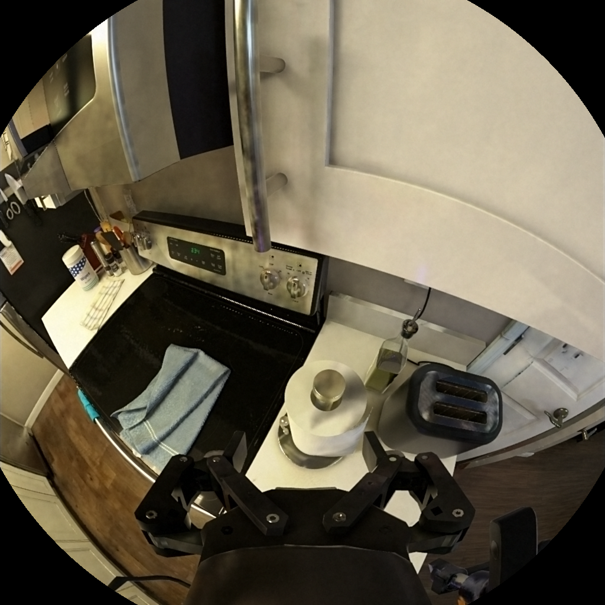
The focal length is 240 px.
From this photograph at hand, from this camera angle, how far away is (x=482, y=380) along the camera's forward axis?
379 mm

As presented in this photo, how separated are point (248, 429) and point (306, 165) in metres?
0.56

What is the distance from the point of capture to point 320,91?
0.09 metres

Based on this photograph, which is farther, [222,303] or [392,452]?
[222,303]

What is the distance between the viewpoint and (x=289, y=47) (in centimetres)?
7.4

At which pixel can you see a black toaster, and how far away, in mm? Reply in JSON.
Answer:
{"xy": [442, 398], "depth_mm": 364}

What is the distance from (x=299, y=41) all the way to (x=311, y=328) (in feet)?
2.12

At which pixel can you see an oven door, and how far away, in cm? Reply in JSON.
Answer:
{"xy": [124, 454], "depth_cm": 46.8}

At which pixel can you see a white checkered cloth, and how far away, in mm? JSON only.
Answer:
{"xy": [94, 314], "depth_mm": 720}

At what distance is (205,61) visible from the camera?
0.09m

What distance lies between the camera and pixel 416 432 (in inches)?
13.76

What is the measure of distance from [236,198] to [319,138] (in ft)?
1.76

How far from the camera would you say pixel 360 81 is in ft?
0.27

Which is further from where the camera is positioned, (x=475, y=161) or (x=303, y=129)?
(x=303, y=129)

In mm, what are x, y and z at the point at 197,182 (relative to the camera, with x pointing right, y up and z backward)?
(-306, 349, -585)

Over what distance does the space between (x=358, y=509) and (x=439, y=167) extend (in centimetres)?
16.8

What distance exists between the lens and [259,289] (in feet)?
1.95

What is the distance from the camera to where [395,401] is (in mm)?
451

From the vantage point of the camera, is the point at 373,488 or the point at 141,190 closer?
the point at 373,488

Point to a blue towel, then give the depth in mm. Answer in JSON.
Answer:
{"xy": [166, 435], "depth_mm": 469}

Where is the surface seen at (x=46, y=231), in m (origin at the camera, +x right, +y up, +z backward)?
(-1.310, 0.364, -0.659)
